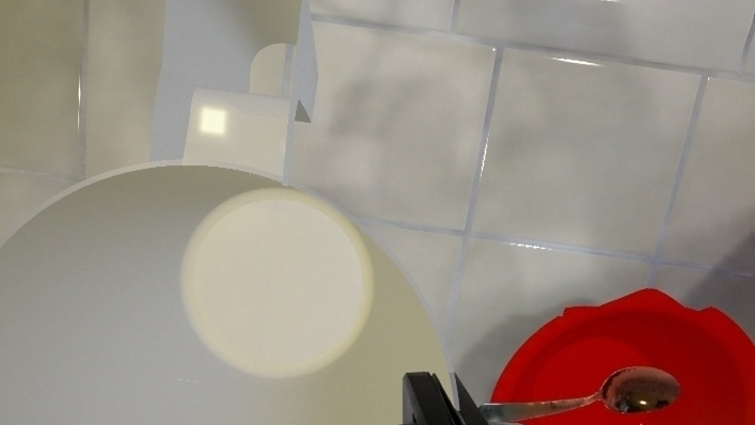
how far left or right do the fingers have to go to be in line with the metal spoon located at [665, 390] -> Approximately 17.4 cm right.
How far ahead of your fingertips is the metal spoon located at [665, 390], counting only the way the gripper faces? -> Around 16.1 cm forward.
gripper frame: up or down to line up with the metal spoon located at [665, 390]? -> It's down.
